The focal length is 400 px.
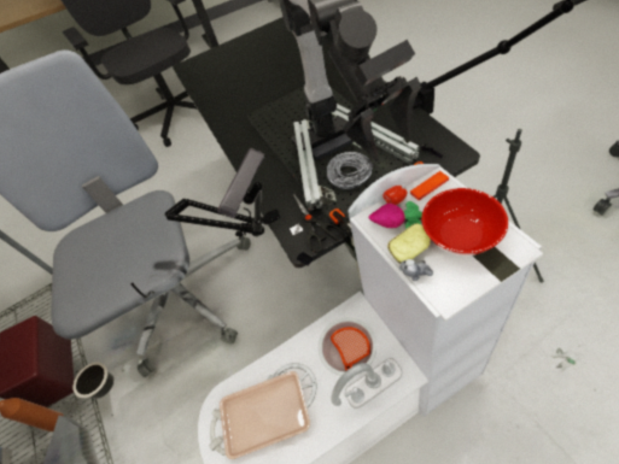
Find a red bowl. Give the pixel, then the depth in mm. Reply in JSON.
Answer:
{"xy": [467, 233], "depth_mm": 787}

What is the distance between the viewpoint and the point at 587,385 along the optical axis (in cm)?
129.9

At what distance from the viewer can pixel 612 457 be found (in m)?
1.174

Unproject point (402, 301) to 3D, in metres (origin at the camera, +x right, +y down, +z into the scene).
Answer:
(0.199, 0.149, 0.840)

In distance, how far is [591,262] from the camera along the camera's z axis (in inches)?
60.87

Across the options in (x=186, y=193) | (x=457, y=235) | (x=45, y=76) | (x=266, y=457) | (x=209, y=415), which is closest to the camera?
(x=457, y=235)

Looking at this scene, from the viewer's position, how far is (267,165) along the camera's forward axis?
4.008ft

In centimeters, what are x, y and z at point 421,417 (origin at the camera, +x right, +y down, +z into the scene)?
(38.4, 63.2, 134.7)

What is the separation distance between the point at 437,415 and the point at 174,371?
40.24 inches

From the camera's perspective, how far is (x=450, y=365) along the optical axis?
1.016 metres

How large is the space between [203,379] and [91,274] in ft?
1.899

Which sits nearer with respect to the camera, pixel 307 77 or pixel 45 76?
pixel 307 77

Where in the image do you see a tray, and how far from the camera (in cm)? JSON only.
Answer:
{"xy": [268, 404], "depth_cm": 102.6}

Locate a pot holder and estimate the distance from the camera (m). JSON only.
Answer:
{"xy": [360, 344], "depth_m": 1.109}

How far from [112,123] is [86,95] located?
0.394ft

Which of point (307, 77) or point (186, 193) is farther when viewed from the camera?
point (186, 193)

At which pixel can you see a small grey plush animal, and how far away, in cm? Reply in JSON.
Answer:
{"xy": [418, 271], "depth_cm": 73.4}

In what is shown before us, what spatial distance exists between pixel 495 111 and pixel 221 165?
160.9 centimetres

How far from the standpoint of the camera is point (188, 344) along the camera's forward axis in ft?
5.560

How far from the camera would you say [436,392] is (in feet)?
3.753

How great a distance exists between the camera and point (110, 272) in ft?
4.577
